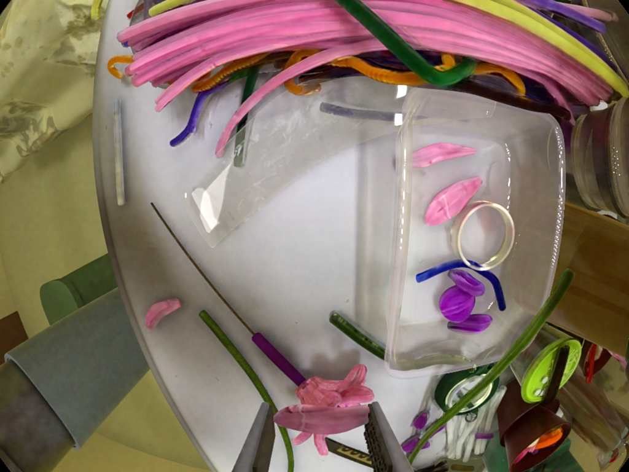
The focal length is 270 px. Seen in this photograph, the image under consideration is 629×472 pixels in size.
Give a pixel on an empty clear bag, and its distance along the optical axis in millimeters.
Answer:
[246,179], 162 millimeters

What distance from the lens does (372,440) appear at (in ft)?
0.328

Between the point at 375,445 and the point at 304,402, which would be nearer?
the point at 375,445

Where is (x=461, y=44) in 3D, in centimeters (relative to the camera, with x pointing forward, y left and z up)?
(8.9, -7.0, 9.1)

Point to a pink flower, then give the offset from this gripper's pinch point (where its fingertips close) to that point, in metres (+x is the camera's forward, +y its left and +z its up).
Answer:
[344,391], offset (0.052, -0.020, -0.013)

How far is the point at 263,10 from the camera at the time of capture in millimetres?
87

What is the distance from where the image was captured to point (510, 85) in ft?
0.347

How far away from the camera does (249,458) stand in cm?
7.9

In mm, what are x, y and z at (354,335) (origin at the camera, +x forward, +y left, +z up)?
(191, -31, -76)

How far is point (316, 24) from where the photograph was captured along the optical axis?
0.089m

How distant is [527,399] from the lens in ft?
0.490

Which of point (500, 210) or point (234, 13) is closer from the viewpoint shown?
point (234, 13)

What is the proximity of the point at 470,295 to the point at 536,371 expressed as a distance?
10.1 centimetres

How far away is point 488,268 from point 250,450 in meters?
0.189

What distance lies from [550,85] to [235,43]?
0.181 metres

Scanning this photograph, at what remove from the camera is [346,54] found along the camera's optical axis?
105mm

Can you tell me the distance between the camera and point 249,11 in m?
0.088
